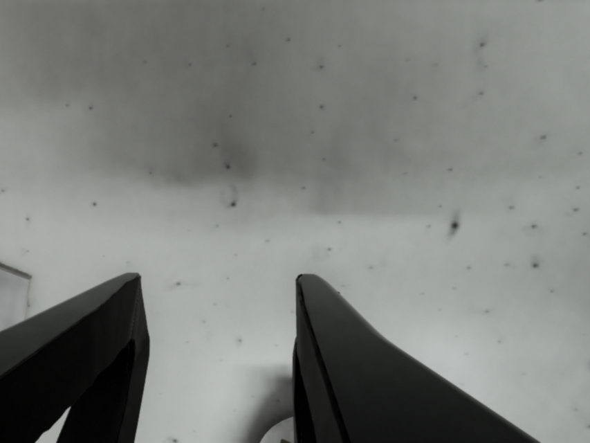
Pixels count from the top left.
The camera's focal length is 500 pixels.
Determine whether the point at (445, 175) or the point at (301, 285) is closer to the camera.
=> The point at (301, 285).
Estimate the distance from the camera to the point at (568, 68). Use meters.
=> 0.101 m.
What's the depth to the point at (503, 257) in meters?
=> 0.114 m.
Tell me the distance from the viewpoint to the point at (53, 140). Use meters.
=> 0.123 m.
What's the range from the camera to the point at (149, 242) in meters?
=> 0.127 m.
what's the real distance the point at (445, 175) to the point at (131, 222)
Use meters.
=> 0.077 m.
